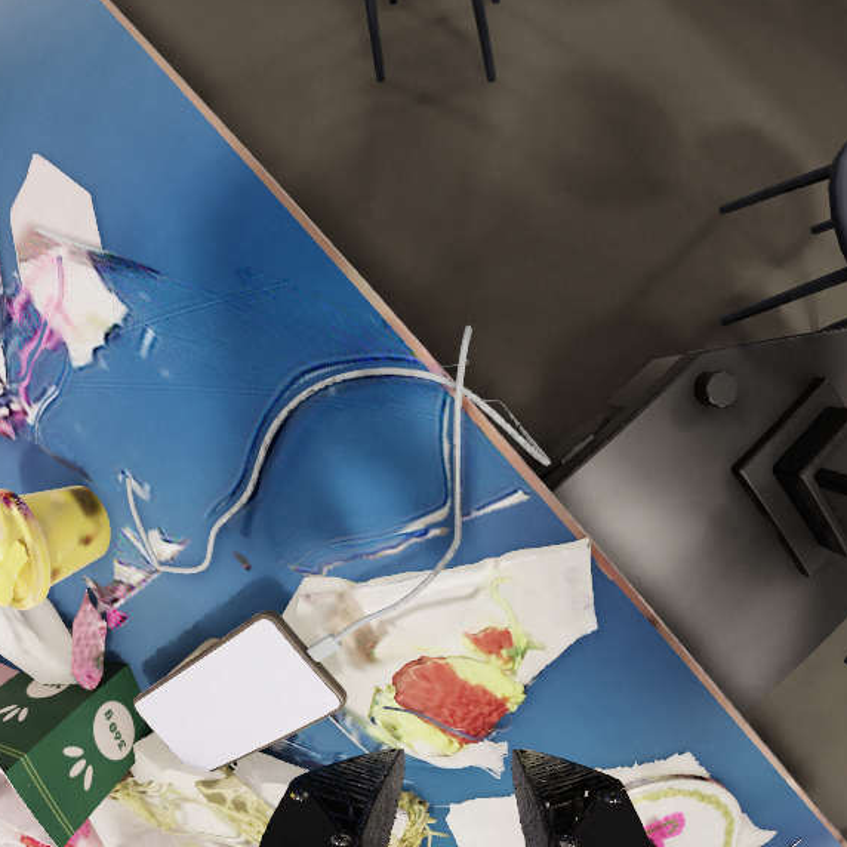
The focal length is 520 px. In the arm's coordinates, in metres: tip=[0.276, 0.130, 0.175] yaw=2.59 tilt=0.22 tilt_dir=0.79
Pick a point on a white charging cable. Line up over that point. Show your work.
White charging cable: at (456, 467)
Going straight down, the gripper lands at: (471, 621)
Offset right in the picture ≈ -0.007 m
Offset up in the picture ≈ 0.092 m
Picture right, in the arm's axes = (cos(yaw), sin(yaw)) = (cos(2.59), sin(2.59)) = (-0.852, 0.524)
Picture up, in the arm's axes = (-sin(yaw), cos(yaw)) = (-0.524, -0.852)
Move = offset right × picture right + offset up × picture up = -0.007 × (-0.852, 0.524) + 0.092 × (-0.524, -0.852) = (-0.042, -0.082) m
Target = tip + move = (0.276, 0.130) + (-0.042, -0.082) = (0.234, 0.048) m
Length of the move = √((-0.042)² + (-0.082)²) = 0.092 m
Lined up already (within 0.02 m)? 0.092 ≥ 0.02, so no
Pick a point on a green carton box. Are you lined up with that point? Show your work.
Green carton box: at (6, 752)
Going straight down, the gripper lands at: (471, 621)
Offset right in the picture ≈ -0.278 m
Offset up in the picture ≈ -0.081 m
Picture right, in the arm's axes = (cos(yaw), sin(yaw)) = (cos(2.59), sin(2.59)) = (-0.852, 0.524)
Picture up, in the arm's axes = (-sin(yaw), cos(yaw)) = (-0.524, -0.852)
Move = offset right × picture right + offset up × picture up = -0.278 × (-0.852, 0.524) + (-0.081) × (-0.524, -0.852) = (0.279, -0.077) m
Target = tip + move = (0.276, 0.130) + (0.279, -0.077) = (0.555, 0.053) m
Length of the move = √(0.279² + (-0.077)²) = 0.289 m
Lined up (within 0.02 m)? 0.289 ≥ 0.02, so no
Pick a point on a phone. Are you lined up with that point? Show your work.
Phone: at (255, 684)
Going straight down, the gripper lands at: (471, 621)
Offset right in the picture ≈ -0.126 m
Offset up in the picture ≈ -0.039 m
Picture right, in the arm's axes = (cos(yaw), sin(yaw)) = (cos(2.59), sin(2.59)) = (-0.852, 0.524)
Picture up, in the arm's axes = (-sin(yaw), cos(yaw)) = (-0.524, -0.852)
Move = offset right × picture right + offset up × picture up = -0.126 × (-0.852, 0.524) + (-0.039) × (-0.524, -0.852) = (0.128, -0.033) m
Target = tip + move = (0.276, 0.130) + (0.128, -0.033) = (0.404, 0.097) m
Length of the move = √(0.128² + (-0.033)²) = 0.132 m
Lined up (within 0.02 m)? 0.132 ≥ 0.02, so no
